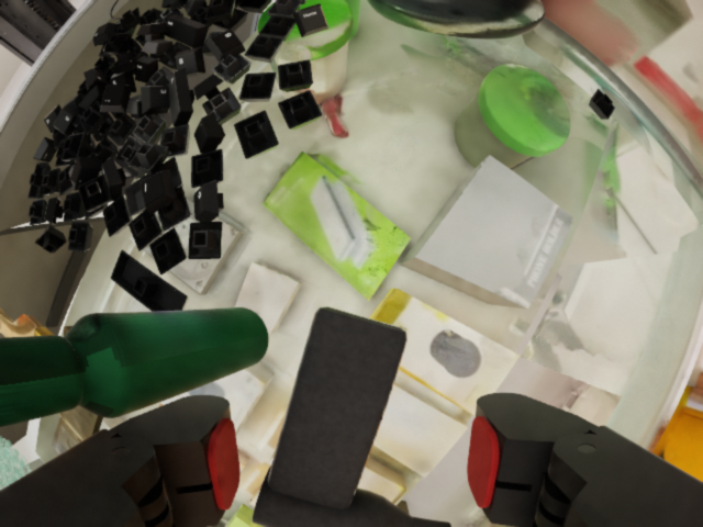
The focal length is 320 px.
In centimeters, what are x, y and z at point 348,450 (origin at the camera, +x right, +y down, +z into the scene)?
(-0.1, 7.8, 11.6)

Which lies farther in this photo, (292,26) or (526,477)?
(292,26)

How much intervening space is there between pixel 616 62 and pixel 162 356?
1.054ft

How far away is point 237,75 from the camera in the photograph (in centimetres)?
14.9

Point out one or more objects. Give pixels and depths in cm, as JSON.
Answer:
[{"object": "black keycap", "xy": [289, 71], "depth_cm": 14.7}, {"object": "green bottle", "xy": [102, 345], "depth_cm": 5.8}]

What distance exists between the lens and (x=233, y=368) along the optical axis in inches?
4.46

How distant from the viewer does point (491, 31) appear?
146 mm

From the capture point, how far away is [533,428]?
8.6cm

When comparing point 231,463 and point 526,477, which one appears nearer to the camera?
point 526,477

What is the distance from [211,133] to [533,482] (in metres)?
0.197

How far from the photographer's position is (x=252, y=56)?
148 mm

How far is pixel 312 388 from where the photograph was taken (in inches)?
4.70

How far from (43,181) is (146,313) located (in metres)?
0.176

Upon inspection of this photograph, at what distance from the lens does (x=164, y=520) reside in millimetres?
60

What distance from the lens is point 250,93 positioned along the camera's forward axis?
0.149 m

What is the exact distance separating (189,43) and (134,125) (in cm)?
6.3

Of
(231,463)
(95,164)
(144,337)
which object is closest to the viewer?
(144,337)

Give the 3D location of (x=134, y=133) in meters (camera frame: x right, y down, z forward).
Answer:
(-0.128, -0.077, 0.146)
